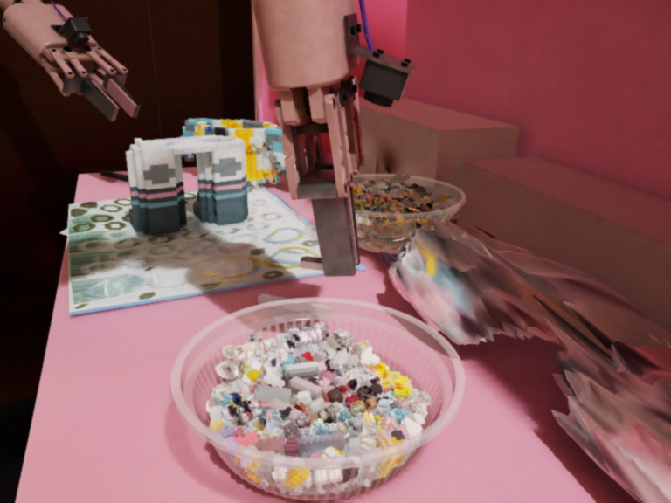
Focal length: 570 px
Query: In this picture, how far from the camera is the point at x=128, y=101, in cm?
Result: 73.2
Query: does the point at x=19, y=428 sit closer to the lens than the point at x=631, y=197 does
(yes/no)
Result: no
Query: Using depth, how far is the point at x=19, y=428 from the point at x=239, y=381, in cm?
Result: 75.1
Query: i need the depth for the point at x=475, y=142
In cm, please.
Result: 66.8
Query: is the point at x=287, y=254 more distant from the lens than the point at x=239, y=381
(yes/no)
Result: yes
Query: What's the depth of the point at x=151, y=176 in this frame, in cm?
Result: 60.2
